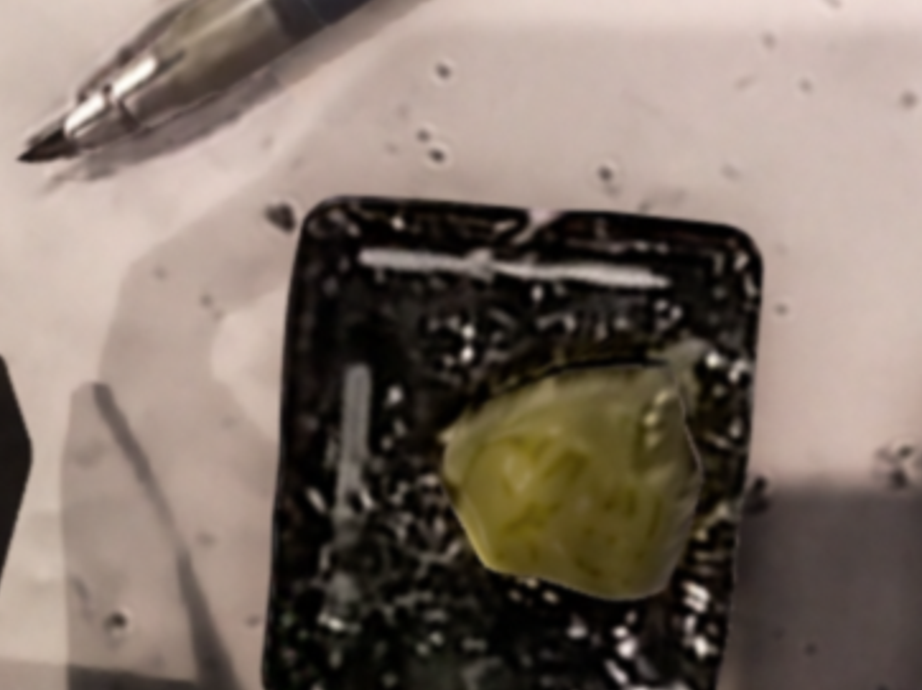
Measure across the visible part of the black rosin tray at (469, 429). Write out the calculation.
Actual size ≈ 4.9 cm
Opposite edges: (278, 453), (743, 489)
Size in pixels = sqrt((743 - 278)^2 + (489 - 453)^2) = 466 px
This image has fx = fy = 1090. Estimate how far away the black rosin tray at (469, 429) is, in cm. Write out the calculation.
Distance = focal length * actual size / size in pixels = 1090 * 4.9 / 466 = 11.5 cm
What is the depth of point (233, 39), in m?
0.109
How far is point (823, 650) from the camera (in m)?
0.121
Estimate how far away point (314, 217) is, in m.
0.114
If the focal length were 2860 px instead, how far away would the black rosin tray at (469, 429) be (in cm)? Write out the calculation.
Distance = focal length * actual size / size in pixels = 2860 * 4.9 / 466 = 30.1 cm
